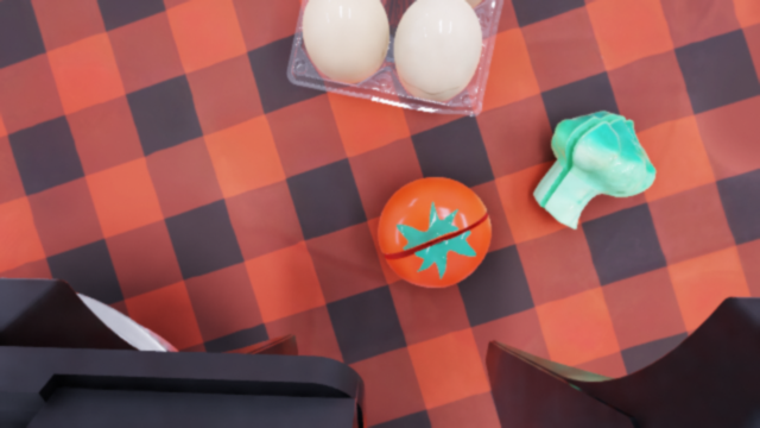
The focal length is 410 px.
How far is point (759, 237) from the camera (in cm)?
23.8
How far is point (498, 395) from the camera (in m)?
0.140
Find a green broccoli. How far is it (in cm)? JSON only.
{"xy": [628, 170], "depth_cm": 18.9}
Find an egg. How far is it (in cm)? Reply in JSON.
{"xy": [442, 65], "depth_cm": 18.6}
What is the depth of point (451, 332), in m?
0.247
